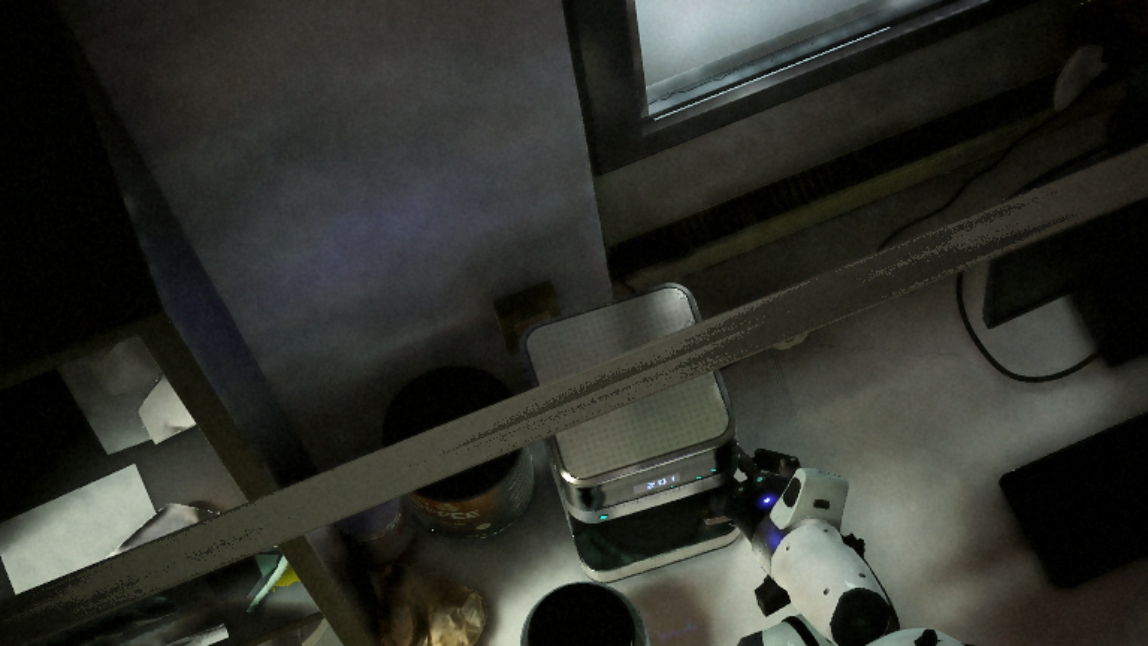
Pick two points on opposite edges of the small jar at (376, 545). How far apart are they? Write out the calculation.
Physical size ≈ 8.5 cm
Opposite edges: (351, 557), (415, 527)
Size in the image = √((415 - 351)² + (557 - 527)²) = 71 px
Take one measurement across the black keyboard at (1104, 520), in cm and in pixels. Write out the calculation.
Physical size ≈ 16.3 cm
Opposite edges: (1071, 444), (1124, 564)
Size in the image = √((1124 - 1071)² + (564 - 444)²) = 131 px
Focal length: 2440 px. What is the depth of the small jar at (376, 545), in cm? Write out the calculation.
Distance = focal length × physical size / size in the image = 2440 × 8.5 / 71 = 292.1 cm
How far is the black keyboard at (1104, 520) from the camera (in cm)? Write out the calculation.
Distance = focal length × physical size / size in the image = 2440 × 16.3 / 131 = 303.6 cm
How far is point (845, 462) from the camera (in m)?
3.12
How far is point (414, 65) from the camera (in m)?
2.34
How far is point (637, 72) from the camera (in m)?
2.76
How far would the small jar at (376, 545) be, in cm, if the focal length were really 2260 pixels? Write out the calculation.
Distance = focal length × physical size / size in the image = 2260 × 8.5 / 71 = 270.6 cm
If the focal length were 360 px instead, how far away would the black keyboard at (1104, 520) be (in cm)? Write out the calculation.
Distance = focal length × physical size / size in the image = 360 × 16.3 / 131 = 44.8 cm
